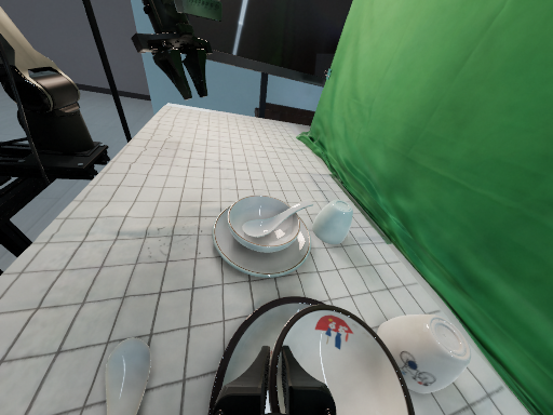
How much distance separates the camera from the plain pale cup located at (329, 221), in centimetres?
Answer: It's about 34.4 cm away.
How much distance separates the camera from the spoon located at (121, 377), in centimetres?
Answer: It's about 17.0 cm away.
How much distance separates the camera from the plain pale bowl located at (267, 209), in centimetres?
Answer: It's about 36.4 cm away.
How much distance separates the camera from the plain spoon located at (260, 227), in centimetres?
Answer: It's about 33.6 cm away.
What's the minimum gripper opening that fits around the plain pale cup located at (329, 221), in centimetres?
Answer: 6.6 cm
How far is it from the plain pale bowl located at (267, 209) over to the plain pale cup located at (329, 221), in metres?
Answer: Somewhere around 0.124 m.
